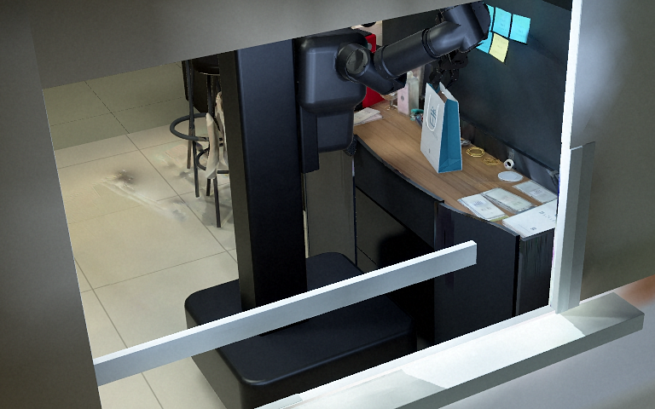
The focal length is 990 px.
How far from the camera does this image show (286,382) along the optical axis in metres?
2.957

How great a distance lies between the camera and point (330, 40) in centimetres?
275.8

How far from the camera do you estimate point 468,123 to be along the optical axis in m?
3.338

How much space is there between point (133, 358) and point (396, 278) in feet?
2.031

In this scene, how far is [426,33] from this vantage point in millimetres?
2539

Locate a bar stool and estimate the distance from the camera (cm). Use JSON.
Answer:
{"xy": [191, 72], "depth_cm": 463.8}

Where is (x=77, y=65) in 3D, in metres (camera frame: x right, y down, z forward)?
(-0.430, -0.240, 1.704)

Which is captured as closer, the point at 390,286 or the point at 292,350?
the point at 390,286

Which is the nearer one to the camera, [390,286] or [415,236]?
[390,286]

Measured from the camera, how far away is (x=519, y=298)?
8.941ft

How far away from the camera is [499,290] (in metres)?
2.807

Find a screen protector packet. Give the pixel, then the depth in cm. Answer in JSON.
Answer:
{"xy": [503, 198], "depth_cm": 299.0}

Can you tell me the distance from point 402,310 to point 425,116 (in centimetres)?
63.9

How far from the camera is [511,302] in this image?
277.3 cm

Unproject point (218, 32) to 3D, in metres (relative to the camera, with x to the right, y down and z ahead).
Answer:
(-0.198, -0.312, 1.801)

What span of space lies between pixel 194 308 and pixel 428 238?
0.811m

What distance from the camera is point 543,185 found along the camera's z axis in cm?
305.4

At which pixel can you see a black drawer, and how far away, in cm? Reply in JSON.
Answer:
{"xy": [379, 181], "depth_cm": 329.8}

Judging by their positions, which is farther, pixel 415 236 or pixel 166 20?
pixel 415 236

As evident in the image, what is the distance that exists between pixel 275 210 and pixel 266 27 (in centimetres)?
116.3
